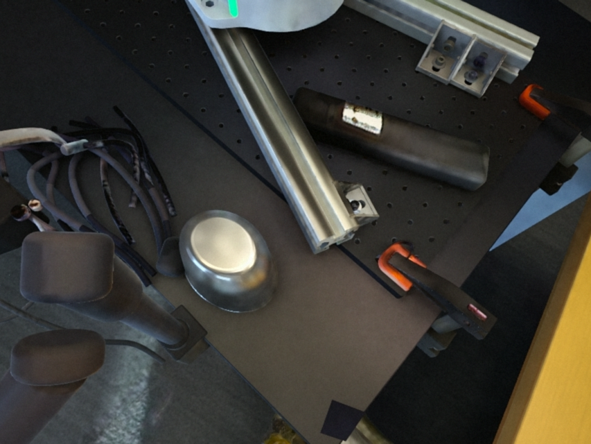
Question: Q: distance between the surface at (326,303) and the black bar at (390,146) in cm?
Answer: The surface at (326,303) and the black bar at (390,146) are 15.9 cm apart.

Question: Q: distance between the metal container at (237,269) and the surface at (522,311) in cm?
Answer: The metal container at (237,269) and the surface at (522,311) are 112.6 cm apart.

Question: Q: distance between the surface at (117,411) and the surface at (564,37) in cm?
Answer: The surface at (117,411) and the surface at (564,37) are 113.6 cm apart.

